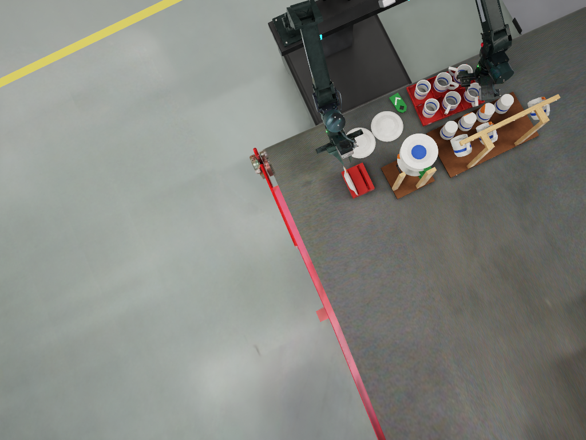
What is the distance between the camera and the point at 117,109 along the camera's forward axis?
2.812 m

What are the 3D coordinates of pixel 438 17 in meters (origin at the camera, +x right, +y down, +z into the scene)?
(0.828, -1.150, 2.726)

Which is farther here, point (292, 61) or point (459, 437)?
point (292, 61)

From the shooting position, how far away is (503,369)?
5.299 ft

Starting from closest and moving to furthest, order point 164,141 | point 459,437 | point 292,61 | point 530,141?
1. point 459,437
2. point 530,141
3. point 292,61
4. point 164,141

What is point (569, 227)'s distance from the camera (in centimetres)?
166.7

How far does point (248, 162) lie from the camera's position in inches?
106.03

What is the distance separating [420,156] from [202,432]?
1.839 metres

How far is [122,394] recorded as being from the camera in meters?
2.558

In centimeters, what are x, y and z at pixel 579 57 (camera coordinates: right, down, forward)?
(105.0, -59.4, 175.4)

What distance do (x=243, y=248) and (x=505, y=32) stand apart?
1.656m

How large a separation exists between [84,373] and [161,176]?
45.22 inches

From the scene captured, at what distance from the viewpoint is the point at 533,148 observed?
171.9 centimetres

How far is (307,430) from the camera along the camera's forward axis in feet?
8.034

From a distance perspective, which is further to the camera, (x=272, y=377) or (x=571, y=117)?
(x=272, y=377)

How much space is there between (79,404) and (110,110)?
1.646 m

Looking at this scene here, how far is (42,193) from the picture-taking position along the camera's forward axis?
2772mm
